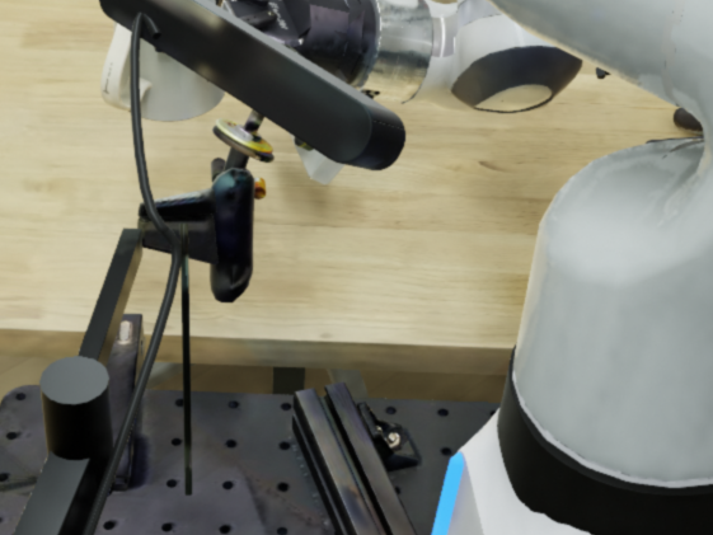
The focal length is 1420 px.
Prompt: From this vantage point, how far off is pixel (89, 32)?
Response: 54.7 inches

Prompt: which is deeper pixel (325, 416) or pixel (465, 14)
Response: pixel (465, 14)

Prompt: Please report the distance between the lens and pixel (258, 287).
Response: 43.9 inches

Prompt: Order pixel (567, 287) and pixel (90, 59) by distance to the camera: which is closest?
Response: pixel (567, 287)

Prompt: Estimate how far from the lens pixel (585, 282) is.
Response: 19.9 inches

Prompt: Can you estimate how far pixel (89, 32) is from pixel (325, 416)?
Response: 29.1 inches

